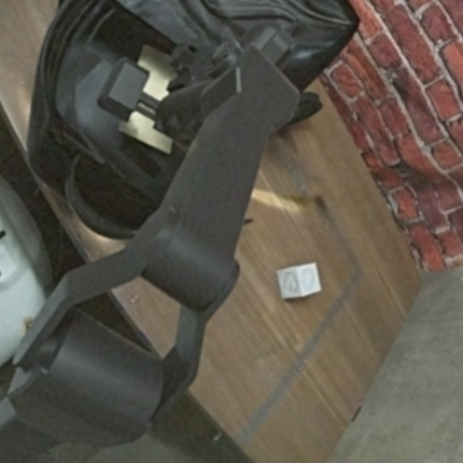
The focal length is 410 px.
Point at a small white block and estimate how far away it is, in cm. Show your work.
Location: (302, 275)
Edges: (280, 285), (318, 277)
Size in the image = sqrt((318 - 280)^2 + (285 - 277)^2) = 39 px
Real size ≈ 7.3 cm
Depth = focal length * real size / size in the image = 410 * 7.3 / 39 = 76.7 cm
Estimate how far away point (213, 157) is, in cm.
23.3
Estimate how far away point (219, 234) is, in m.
0.209
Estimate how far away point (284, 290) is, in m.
0.741
